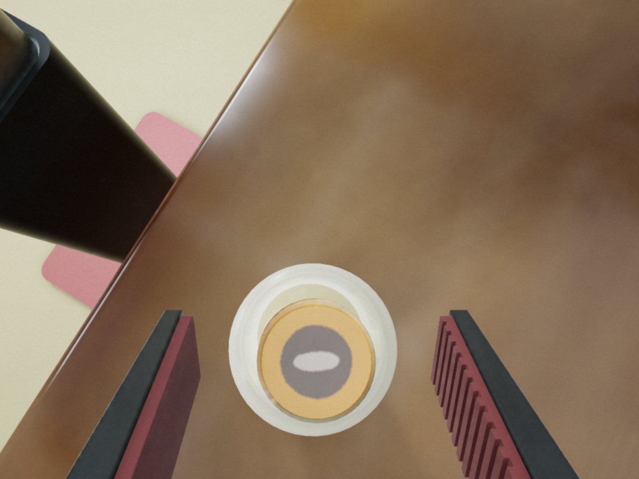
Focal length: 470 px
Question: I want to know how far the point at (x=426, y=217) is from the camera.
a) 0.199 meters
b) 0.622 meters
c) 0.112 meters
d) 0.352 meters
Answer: d) 0.352 meters

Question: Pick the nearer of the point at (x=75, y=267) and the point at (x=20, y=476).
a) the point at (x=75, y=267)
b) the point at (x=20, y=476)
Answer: b) the point at (x=20, y=476)

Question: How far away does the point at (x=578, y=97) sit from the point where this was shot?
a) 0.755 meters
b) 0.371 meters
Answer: b) 0.371 meters

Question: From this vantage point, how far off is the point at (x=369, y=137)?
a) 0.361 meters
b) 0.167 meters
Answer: a) 0.361 meters

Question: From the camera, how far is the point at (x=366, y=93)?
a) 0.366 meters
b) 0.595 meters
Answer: a) 0.366 meters

